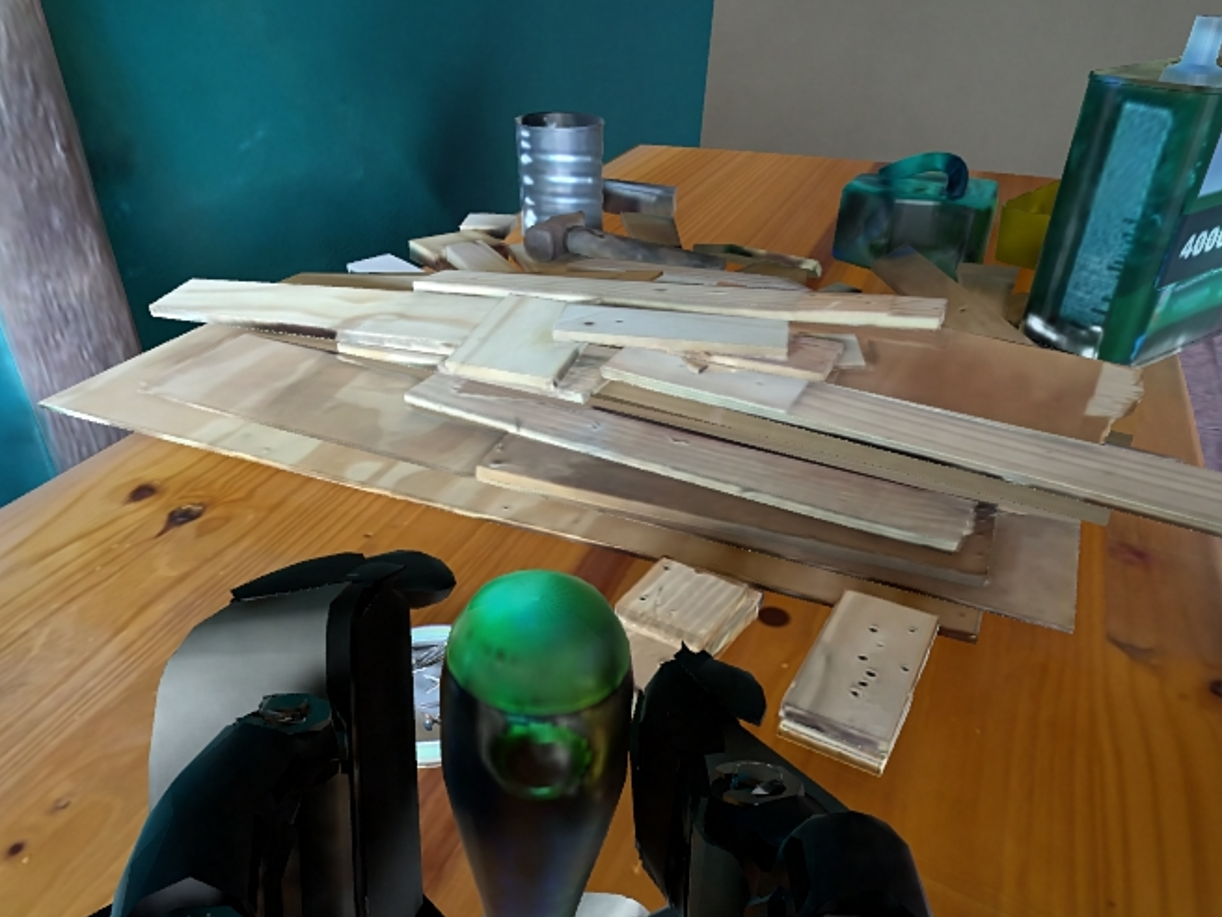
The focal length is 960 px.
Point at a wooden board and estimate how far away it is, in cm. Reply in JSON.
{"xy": [828, 487], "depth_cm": 61.3}
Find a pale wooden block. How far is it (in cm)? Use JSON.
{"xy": [889, 660], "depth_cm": 46.5}
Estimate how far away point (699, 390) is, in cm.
66.5
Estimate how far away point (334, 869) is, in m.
0.092
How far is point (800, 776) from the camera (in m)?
0.112
